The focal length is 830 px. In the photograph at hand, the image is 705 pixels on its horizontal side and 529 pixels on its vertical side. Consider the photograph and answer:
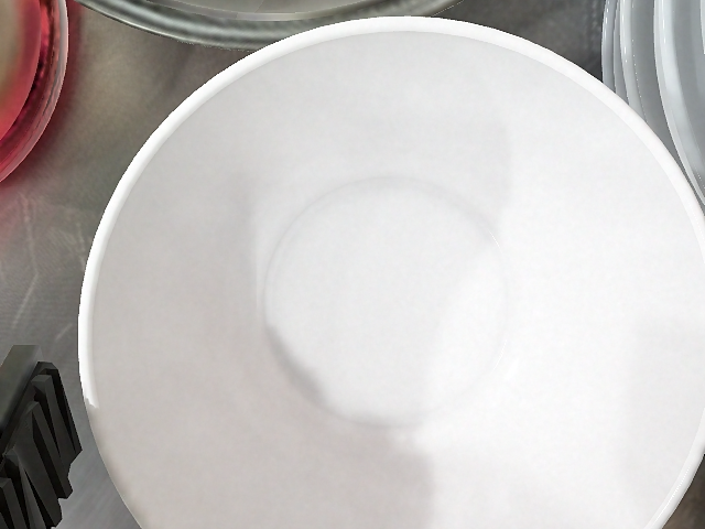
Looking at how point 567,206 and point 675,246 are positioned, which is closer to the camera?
point 675,246

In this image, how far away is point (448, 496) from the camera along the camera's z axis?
0.494 feet

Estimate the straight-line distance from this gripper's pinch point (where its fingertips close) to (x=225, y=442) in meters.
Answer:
0.037

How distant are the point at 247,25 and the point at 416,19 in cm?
9.6

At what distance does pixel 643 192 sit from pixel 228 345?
0.078 meters

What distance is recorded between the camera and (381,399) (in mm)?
162

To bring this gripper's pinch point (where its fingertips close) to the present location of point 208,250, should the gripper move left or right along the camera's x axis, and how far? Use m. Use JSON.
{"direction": "left", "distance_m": 0.032}

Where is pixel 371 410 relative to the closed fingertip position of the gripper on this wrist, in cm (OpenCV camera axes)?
(-0.2, 0.9, 3.7)

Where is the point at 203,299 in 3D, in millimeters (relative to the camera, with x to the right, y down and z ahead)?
(-27, 6, 149)

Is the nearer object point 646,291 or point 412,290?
point 646,291

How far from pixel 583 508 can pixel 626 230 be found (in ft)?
0.147

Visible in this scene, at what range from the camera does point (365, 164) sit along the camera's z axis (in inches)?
6.09

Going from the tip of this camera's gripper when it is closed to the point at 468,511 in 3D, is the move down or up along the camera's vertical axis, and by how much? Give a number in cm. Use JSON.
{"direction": "down", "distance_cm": 2.4}

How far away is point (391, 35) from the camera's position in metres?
0.114

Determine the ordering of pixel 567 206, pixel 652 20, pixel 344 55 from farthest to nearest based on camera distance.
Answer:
pixel 652 20 > pixel 567 206 > pixel 344 55

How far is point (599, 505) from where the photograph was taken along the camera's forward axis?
130mm

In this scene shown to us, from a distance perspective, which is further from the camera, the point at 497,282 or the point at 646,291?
the point at 497,282

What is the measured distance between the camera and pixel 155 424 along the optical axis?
0.131 m

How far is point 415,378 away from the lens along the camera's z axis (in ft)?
0.531

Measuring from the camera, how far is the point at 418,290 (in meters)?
0.160

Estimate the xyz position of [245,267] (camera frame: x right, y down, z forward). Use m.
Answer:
(-0.020, 0.001, 0.156)

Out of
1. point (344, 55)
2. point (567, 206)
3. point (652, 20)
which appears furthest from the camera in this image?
point (652, 20)

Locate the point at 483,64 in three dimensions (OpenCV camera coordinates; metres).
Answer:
(0.019, -0.029, 0.120)

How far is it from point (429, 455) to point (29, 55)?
0.189 meters

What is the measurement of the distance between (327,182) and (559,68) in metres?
0.055

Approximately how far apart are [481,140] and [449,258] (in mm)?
25

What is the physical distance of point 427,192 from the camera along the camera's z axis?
6.22 inches
